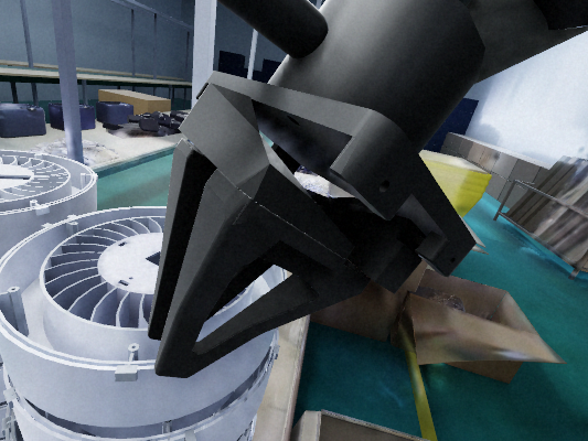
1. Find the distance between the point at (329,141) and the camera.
About 0.074 m.
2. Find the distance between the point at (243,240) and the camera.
About 0.076 m.
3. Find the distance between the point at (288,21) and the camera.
About 0.080 m.
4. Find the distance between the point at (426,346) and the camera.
About 1.181 m.
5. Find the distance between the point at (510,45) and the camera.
About 0.103 m.
